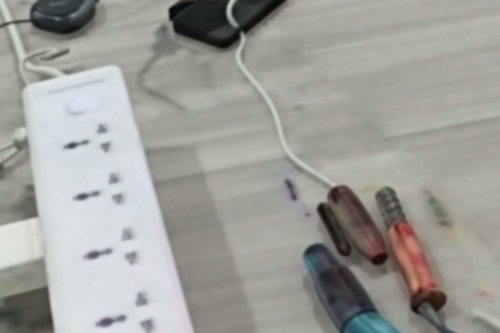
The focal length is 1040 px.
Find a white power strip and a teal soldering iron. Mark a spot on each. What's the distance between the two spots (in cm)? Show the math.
White power strip: at (96, 218), depth ≈ 60.7 cm
Teal soldering iron: at (371, 328), depth ≈ 58.4 cm
Gap in the image plane ≈ 16.8 cm
Depth gap = 60.7 − 58.4 = 2.3 cm
Total distance = √(gap in the image plane² + depth gap²) = √(16.8² + 2.3²) = 17.0 cm
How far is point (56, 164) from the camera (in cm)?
65.0
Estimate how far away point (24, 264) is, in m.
0.62
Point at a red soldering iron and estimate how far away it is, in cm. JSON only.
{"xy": [419, 280], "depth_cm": 61.3}
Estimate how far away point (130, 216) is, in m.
0.60
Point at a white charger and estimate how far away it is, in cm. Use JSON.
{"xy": [16, 245], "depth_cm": 63.3}
